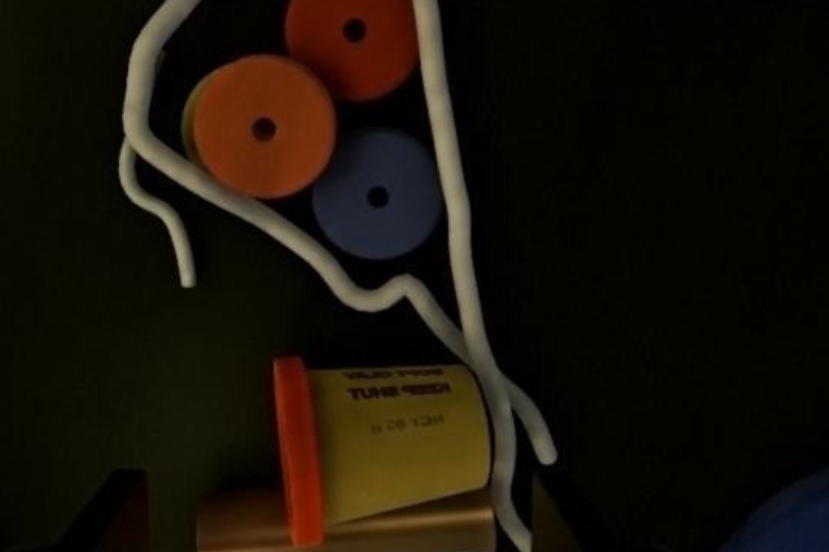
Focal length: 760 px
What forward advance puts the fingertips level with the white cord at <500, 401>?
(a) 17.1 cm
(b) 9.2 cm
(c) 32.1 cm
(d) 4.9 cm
(d) 4.9 cm
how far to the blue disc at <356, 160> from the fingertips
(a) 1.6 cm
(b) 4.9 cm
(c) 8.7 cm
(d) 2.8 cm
(c) 8.7 cm
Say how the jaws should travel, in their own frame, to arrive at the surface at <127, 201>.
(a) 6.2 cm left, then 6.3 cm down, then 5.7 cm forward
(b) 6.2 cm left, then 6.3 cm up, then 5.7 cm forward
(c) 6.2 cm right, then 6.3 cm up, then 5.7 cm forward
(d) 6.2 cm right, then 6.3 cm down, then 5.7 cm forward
(b) 6.2 cm left, then 6.3 cm up, then 5.7 cm forward
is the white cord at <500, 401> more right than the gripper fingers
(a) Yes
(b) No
(a) Yes
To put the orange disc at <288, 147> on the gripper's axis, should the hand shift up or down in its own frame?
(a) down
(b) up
(b) up
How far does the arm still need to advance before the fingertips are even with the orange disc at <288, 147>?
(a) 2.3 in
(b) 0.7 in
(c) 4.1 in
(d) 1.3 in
(d) 1.3 in
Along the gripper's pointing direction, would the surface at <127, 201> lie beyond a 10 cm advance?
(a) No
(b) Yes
(a) No
